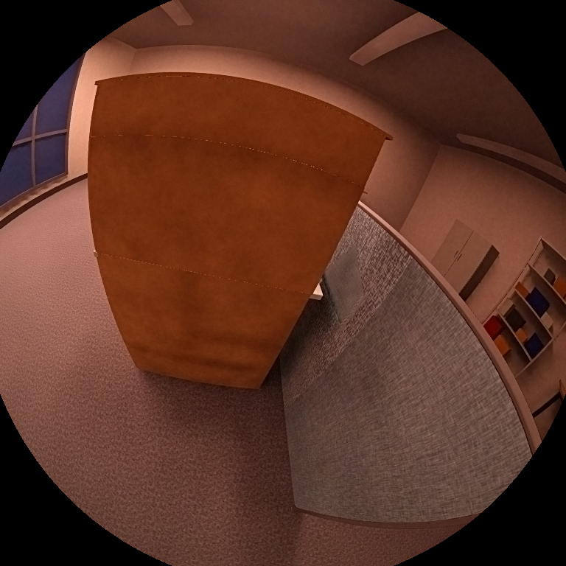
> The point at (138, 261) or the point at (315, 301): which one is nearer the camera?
The point at (138, 261)
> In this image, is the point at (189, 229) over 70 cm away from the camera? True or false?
False
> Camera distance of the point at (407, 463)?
Approximately 23.1 cm
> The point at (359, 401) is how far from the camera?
Approximately 42.8 cm
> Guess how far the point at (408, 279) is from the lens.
Approximately 37.4 cm
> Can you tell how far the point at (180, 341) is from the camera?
Approximately 64.3 cm
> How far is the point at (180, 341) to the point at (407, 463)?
Approximately 72.3 cm
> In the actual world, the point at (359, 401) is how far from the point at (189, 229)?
Approximately 55.5 cm
